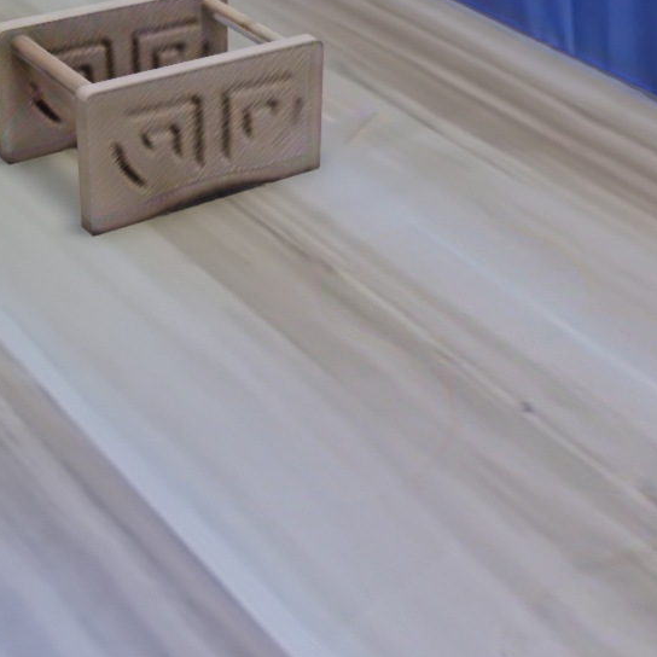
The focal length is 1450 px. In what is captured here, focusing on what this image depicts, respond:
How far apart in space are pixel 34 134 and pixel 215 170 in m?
0.083

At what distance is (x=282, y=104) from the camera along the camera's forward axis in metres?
0.593

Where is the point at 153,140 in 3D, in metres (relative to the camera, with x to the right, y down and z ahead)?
(-0.068, -0.072, 0.563)

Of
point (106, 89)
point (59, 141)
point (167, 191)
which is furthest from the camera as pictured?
point (59, 141)

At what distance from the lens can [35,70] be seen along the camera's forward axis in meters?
0.600

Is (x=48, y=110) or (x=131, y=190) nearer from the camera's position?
(x=131, y=190)

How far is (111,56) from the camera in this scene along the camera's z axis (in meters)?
0.619

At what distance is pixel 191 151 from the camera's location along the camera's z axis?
576 mm

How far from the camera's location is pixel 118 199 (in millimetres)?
566

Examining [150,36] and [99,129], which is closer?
[99,129]

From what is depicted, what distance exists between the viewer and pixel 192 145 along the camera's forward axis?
57.5 centimetres

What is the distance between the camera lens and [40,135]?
61.7 centimetres

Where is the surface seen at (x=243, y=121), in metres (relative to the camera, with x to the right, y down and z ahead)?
(-0.035, -0.083, 0.585)

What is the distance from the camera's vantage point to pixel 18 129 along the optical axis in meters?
0.609

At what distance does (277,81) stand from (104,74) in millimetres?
83

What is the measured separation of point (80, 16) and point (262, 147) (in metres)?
0.093

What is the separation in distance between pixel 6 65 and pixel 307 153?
0.127 m
